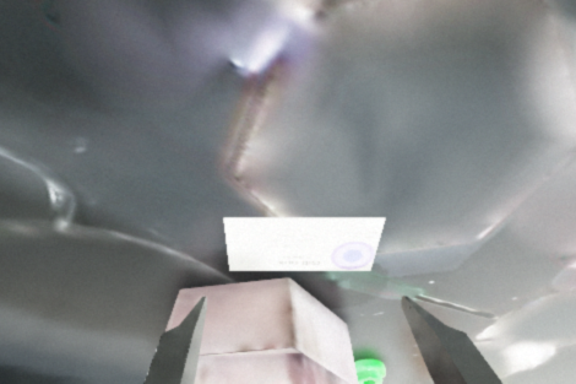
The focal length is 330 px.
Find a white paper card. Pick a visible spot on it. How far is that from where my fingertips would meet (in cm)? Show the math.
Where the fingertips would meet: at (303, 290), depth ≈ 18.1 cm
White paper card: at (321, 244), depth ≈ 20.3 cm
Ahead = object depth − fingertip depth = 20.3 − 18.1 = 2.2 cm
Right of the fingertips ≈ 1.4 cm
Down from the fingertips ≈ -1.9 cm
Total distance = √(ahead² + right² + down²) = √(2.2² + 1.4² + (-1.9)²) = 3.2 cm
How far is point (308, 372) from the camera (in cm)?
18.7
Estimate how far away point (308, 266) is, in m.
0.216
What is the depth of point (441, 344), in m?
0.130
